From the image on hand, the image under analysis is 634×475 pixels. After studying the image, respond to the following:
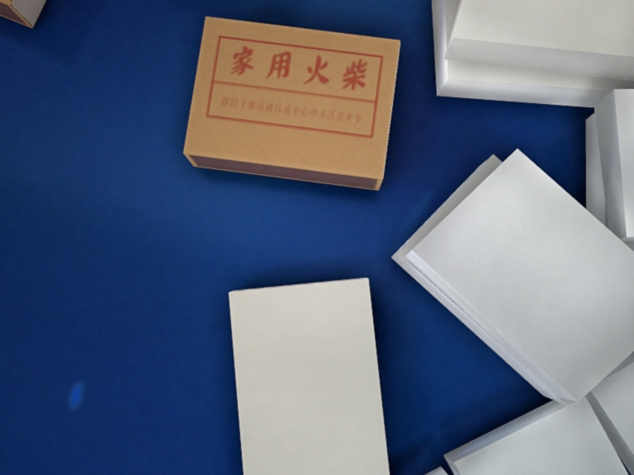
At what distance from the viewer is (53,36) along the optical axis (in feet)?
0.649

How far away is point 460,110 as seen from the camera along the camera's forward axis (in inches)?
7.61

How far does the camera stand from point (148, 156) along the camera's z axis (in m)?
0.193

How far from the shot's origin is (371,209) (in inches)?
7.49

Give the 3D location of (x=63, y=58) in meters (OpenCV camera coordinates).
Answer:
(-0.070, -0.049, 0.197)

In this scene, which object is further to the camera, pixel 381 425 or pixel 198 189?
pixel 198 189

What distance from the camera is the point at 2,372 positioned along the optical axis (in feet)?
0.611

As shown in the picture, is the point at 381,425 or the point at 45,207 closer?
the point at 381,425

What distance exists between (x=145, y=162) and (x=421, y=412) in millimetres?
98

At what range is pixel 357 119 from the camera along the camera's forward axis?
0.177 metres

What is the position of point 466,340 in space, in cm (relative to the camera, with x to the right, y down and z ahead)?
(3.8, 2.7, 18.5)

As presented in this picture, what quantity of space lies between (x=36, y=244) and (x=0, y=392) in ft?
0.129

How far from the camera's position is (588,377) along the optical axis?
15.7cm

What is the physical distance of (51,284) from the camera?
0.620 feet

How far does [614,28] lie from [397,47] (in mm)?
51
